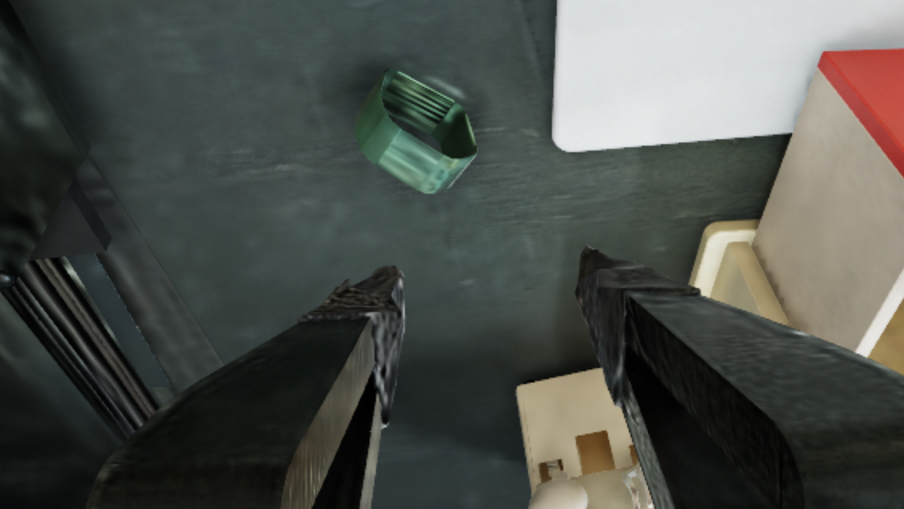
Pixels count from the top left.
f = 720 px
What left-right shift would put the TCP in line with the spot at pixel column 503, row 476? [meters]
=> right by 0.033 meters
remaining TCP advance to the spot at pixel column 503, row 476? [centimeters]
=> 20.4 centimeters
